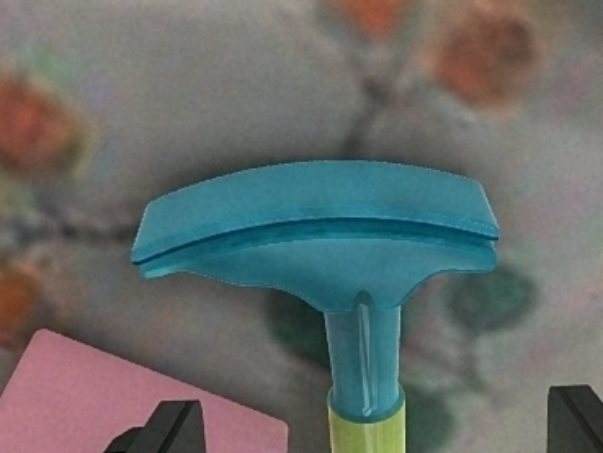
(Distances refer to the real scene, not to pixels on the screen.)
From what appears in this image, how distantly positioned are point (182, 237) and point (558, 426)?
8.0 cm

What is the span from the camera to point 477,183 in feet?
0.57

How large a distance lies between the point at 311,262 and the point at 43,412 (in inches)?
2.82

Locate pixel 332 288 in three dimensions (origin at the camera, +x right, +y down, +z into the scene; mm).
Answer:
(7, 13, 167)

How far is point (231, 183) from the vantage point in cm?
17.1

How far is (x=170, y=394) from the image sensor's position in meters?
0.20

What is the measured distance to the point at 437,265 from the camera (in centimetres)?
16.4

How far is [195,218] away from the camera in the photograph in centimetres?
16.2

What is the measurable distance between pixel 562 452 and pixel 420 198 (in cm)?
5.7

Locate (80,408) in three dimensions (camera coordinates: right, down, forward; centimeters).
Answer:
(-5.1, 4.2, 18.8)

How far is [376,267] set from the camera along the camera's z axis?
0.16 metres

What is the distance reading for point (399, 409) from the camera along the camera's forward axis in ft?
0.62

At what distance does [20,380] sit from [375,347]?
0.268ft

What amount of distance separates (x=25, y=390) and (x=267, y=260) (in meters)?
0.07

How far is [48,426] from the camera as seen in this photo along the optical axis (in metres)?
0.18

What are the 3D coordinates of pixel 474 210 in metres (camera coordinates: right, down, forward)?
(0.036, -0.003, 0.162)

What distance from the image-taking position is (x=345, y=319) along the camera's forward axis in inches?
6.80
